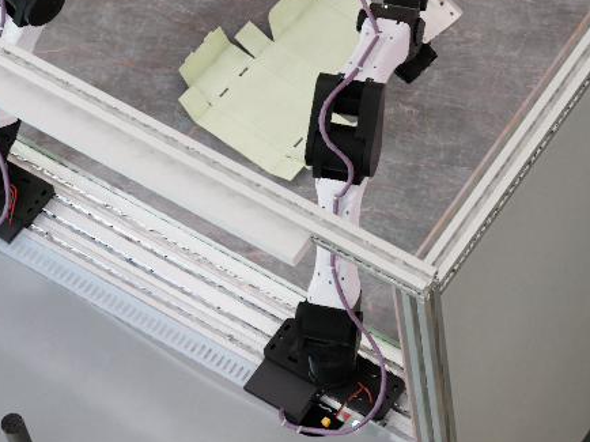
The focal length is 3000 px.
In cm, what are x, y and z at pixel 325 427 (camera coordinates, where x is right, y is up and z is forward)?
(4.3, -28.9, 419.9)

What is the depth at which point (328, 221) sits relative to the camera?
10.521 ft

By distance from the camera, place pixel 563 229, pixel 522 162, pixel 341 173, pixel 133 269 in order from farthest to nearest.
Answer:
pixel 133 269, pixel 341 173, pixel 563 229, pixel 522 162

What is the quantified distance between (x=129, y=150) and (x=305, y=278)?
1.011 meters

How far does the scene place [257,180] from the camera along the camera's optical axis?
10.629 ft

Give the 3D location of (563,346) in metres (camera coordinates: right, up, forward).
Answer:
(0.346, -0.161, 3.874)

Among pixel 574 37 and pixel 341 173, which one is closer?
pixel 574 37

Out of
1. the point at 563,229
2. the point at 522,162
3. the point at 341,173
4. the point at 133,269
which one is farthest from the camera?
the point at 133,269

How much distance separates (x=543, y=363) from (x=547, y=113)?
614 millimetres

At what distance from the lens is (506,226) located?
135.15 inches

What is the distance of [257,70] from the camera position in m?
4.452

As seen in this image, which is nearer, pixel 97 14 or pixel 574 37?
pixel 574 37

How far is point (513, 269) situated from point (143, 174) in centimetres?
50.5

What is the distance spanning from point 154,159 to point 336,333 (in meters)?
0.837

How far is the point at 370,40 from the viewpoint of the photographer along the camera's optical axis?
158.88 inches

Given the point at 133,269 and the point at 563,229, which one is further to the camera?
the point at 133,269

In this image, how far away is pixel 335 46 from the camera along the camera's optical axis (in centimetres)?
445.8

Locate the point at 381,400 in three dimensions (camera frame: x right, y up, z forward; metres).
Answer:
(0.116, -0.242, 4.046)

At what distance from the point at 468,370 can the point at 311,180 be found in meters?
0.843

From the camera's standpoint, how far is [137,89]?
4.458 metres

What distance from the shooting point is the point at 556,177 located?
351.3 centimetres

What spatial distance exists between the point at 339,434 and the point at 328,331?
14.4 centimetres

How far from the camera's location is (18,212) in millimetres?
4345
